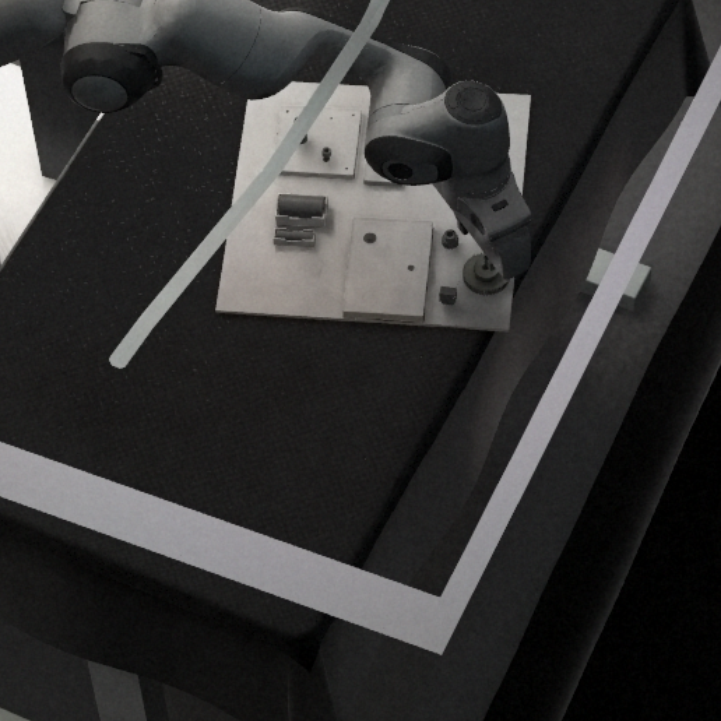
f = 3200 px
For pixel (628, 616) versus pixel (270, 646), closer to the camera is pixel (270, 646).
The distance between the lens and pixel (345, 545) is 3.98 meters.
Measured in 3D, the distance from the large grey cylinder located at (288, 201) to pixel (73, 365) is 0.36 meters.
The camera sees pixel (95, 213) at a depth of 4.27 meters.
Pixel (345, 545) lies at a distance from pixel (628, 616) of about 0.95 meters.
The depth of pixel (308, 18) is 3.92 meters.
